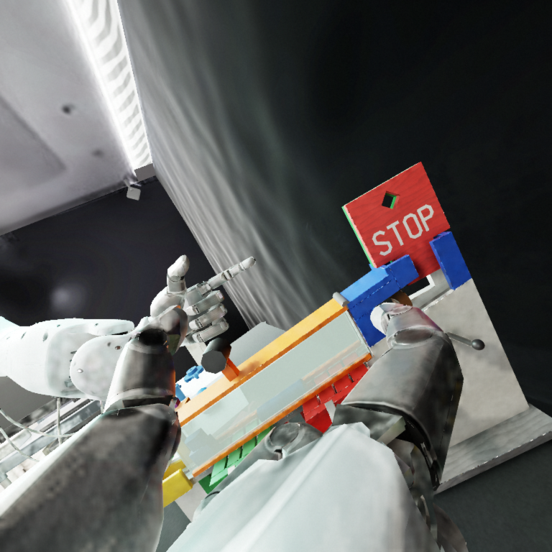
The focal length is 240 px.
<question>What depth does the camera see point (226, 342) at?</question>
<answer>roughly 21.3 cm</answer>
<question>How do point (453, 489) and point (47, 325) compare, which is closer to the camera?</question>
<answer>point (453, 489)</answer>
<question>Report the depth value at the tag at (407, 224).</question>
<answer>roughly 18.7 cm</answer>
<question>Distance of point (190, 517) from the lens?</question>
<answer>roughly 24.3 cm</answer>
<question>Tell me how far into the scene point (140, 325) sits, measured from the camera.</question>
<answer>roughly 35.2 cm</answer>
